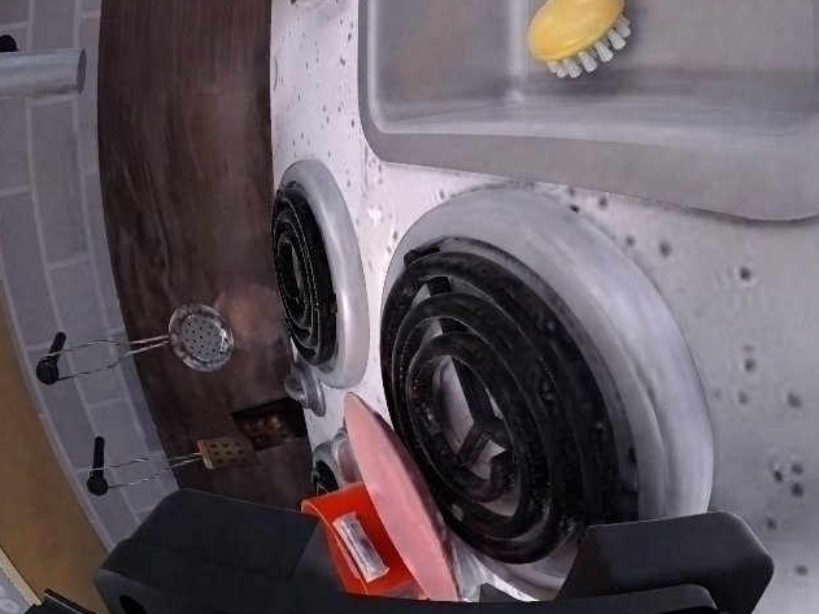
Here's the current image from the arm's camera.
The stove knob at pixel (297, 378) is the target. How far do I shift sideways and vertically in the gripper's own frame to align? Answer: 11.8 cm to the left, 1.4 cm down
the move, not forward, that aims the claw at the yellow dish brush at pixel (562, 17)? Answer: 3.9 cm to the right, 18.4 cm up
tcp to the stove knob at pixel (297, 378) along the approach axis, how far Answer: 20.0 cm
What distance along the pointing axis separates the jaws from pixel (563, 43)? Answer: 4.5 cm
